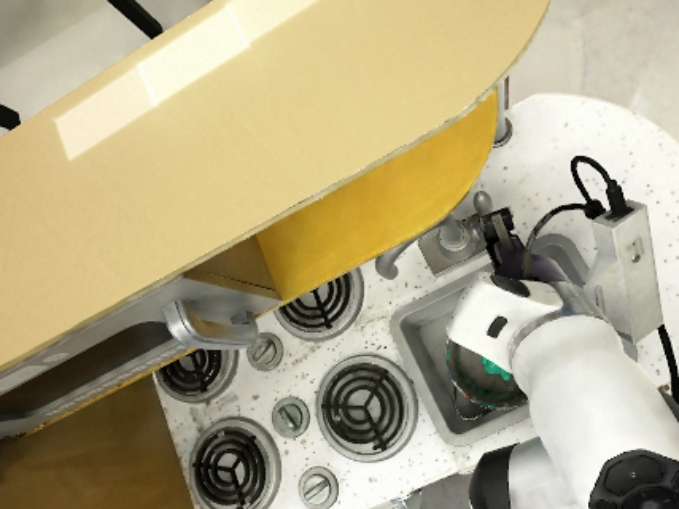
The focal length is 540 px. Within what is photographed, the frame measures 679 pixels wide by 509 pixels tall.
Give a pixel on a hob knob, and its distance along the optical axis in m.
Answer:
(314,487), 0.678 m

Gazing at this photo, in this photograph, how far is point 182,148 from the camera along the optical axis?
334 mm

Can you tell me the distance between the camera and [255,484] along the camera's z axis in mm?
702

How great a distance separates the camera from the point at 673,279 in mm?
615

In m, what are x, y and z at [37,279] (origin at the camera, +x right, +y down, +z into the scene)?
(-0.196, 0.016, 0.350)

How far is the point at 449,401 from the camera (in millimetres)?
716

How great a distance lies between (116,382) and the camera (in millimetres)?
509

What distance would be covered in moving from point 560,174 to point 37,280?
58.5 cm

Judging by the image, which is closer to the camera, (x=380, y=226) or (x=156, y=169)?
(x=156, y=169)

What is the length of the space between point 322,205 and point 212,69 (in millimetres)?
182

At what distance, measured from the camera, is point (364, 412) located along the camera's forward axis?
68.0cm

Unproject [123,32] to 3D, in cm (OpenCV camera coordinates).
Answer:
(-66.8, -68.6, 166.8)

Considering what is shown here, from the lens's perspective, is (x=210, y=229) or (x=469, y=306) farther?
(x=469, y=306)

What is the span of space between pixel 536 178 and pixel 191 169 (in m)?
0.491

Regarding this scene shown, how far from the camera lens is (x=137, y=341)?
0.442 meters

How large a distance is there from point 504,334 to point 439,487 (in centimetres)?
88.0

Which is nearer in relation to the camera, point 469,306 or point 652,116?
point 469,306

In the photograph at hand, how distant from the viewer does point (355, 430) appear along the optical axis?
677 millimetres

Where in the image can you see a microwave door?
(207,304)
